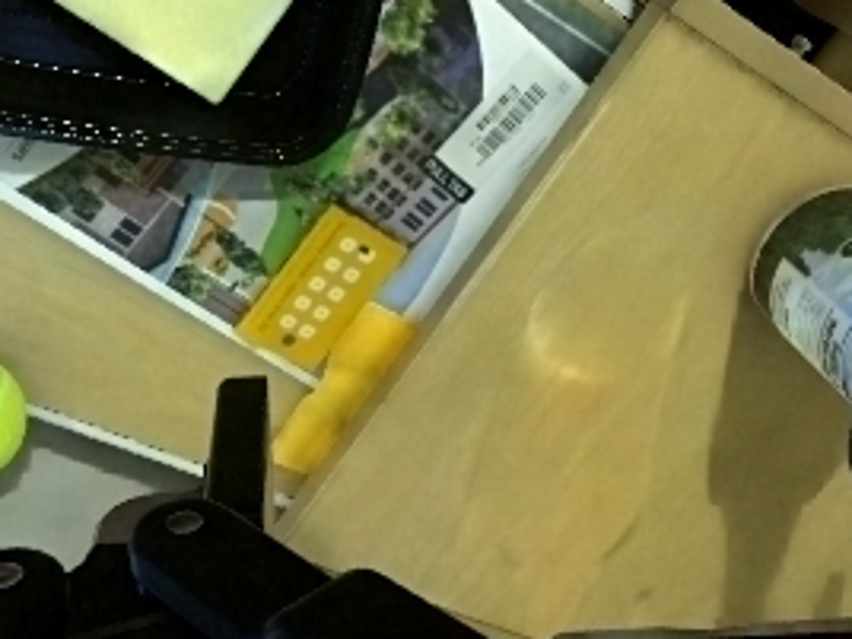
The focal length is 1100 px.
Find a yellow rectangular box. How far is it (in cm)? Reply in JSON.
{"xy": [351, 268], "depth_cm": 57.3}
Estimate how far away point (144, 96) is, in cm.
50.3
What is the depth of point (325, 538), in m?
0.629
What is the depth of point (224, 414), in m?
0.145
